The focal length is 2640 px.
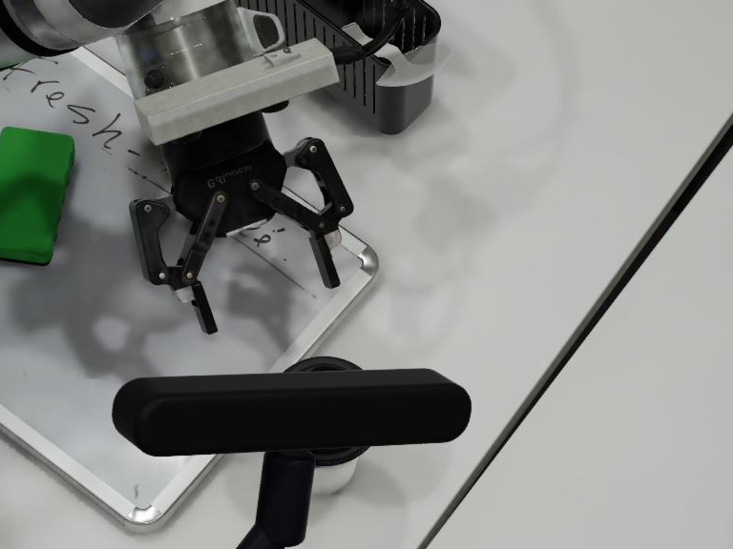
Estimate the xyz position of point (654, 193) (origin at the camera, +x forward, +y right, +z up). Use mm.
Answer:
(2018, 220, 62)

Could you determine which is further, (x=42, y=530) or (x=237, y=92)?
(x=42, y=530)

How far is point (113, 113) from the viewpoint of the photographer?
202.2 cm

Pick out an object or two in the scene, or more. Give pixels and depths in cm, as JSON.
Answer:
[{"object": "green eraser", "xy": [20, 168], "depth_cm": 196.9}, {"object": "translucent utensil", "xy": [434, 60], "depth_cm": 187.1}]

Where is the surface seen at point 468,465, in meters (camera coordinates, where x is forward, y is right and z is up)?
(1.911, 0.074, -0.139)

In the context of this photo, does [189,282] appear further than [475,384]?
No

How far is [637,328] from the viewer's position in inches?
77.31

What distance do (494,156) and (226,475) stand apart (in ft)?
1.095

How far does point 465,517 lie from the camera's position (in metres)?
1.892

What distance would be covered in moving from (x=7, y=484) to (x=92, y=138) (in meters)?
0.284

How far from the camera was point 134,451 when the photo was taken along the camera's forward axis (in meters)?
1.894

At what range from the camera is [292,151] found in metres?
1.835

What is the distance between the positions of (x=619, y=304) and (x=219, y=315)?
29.9cm

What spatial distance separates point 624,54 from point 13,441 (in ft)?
1.866

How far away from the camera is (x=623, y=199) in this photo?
6.610ft

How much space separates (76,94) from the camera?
202.8 cm

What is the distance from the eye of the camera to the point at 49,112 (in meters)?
2.020

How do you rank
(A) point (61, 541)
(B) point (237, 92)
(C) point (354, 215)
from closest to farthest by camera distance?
1. (B) point (237, 92)
2. (A) point (61, 541)
3. (C) point (354, 215)
